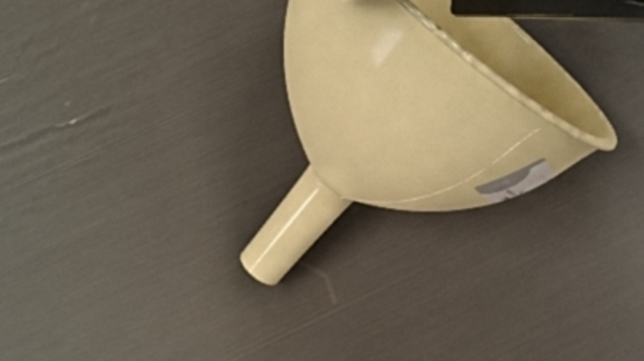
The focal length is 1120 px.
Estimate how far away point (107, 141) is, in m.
0.402
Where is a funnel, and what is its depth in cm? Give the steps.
Location: (487, 136)
Opposite edges: (287, 87), (613, 148)
Apparent span = √((613 − 287)² + (148 − 87)²) = 332 px
True span ≈ 9.8 cm
Distance from the camera = focal length × true span / apparent span = 1120 × 9.8 / 332 = 33.1 cm
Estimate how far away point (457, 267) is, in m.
0.390
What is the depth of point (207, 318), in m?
0.387
